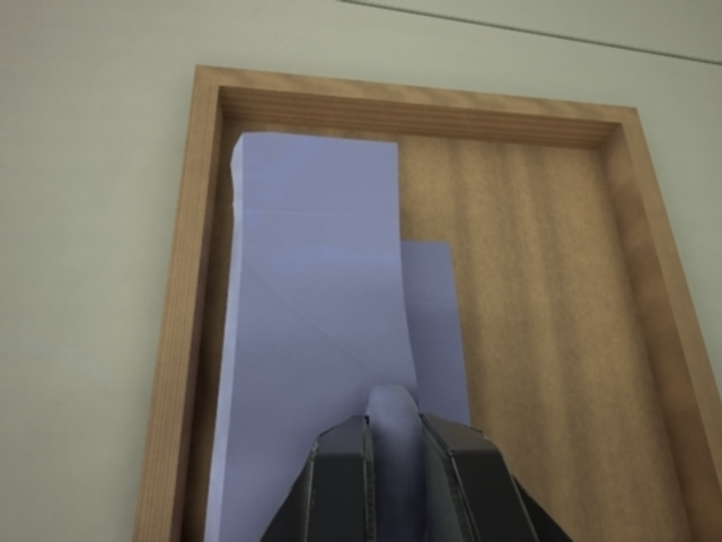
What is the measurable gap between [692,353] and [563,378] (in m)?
0.04

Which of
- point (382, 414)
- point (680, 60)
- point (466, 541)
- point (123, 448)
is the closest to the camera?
point (466, 541)

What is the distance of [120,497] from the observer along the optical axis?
0.15 meters

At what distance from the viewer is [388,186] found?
14.0 centimetres

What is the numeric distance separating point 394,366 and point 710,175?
0.19 metres

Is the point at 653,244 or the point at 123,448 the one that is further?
the point at 653,244

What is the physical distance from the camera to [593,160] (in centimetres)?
21.9

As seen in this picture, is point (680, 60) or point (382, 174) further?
point (680, 60)

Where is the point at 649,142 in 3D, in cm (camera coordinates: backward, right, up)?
(-23.9, 12.3, 5.5)

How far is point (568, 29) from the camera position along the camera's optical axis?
26.2 centimetres

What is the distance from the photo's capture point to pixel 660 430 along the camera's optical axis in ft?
0.58

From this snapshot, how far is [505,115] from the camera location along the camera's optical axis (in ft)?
0.66

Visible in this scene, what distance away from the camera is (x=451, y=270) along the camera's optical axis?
18.8 centimetres

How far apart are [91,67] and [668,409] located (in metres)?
0.23

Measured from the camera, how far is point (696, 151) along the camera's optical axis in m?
0.24

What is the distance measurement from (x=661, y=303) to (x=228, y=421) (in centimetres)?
14.3

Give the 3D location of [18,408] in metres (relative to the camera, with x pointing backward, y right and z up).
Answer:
(-0.161, -0.095, -0.038)
